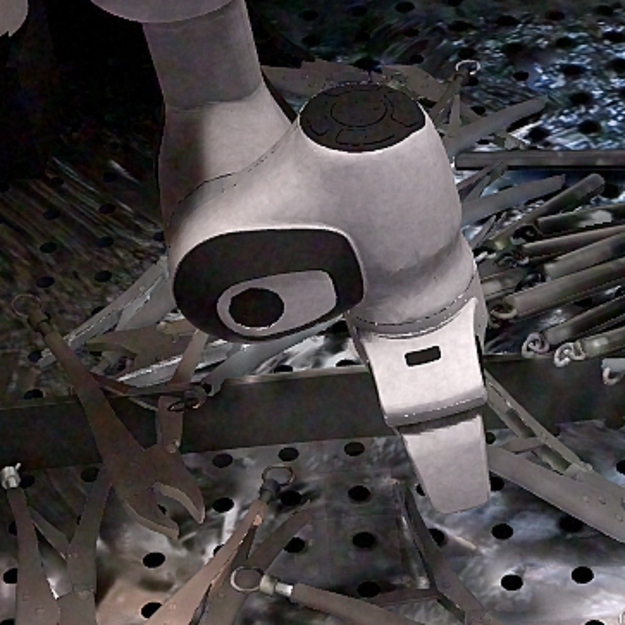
Operator: Using depth, how far is point x=622, y=207 from the open grey pliers @ x=608, y=496 in metres? No need to be exact. Leave out the unit.
Robot: 0.3
Operator: Is it point x=186, y=260 or point x=16, y=433 that's farther from the camera?
Robot: point x=16, y=433
Operator: What distance is the open grey pliers @ x=608, y=496 from the camera at in metres? No need to be exact. Leave out the unit.
Robot: 1.3
Operator: camera-to-point x=262, y=443 minus camera-to-point x=419, y=195 in metres? No need to be exact. Leave out the unit.
Robot: 0.4
